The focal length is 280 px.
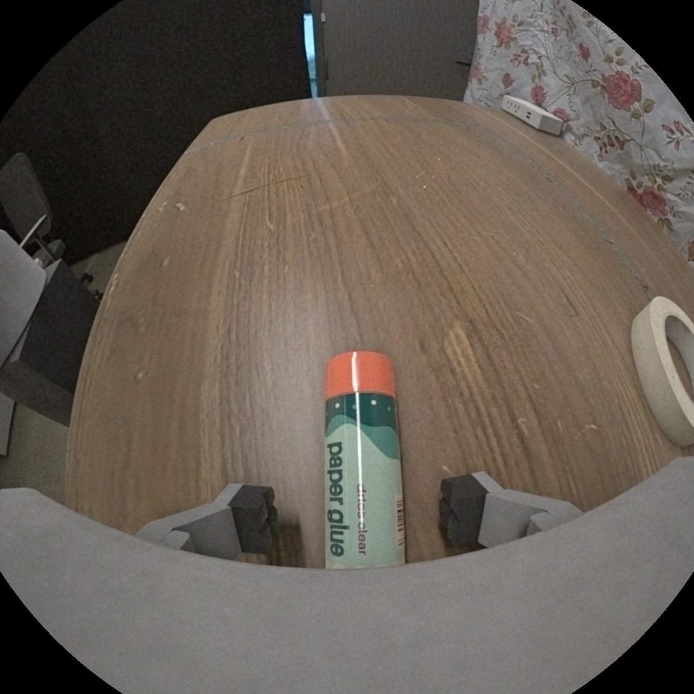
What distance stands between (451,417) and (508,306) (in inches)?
3.03

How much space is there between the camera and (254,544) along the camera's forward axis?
0.218ft

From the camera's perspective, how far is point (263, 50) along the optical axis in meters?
0.835

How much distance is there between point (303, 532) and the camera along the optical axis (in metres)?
0.094

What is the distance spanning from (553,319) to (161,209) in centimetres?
33.8

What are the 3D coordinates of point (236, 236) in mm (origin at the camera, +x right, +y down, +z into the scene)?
(-78, -78, 180)

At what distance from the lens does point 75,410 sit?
0.117 m

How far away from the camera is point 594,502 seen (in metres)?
0.087

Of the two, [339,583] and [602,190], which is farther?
[602,190]

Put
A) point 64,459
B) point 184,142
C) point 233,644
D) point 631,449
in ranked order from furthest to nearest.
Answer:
point 184,142 → point 64,459 → point 631,449 → point 233,644

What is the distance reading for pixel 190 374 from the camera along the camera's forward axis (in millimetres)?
129

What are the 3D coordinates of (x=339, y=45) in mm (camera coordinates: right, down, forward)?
(-42, -1591, 896)

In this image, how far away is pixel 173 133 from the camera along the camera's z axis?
1.101 meters

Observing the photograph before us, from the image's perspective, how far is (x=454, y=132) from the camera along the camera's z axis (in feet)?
0.971

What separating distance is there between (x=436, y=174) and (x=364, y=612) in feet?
0.941

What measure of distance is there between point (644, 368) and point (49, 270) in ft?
1.872

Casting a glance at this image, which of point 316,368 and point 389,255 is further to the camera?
point 389,255
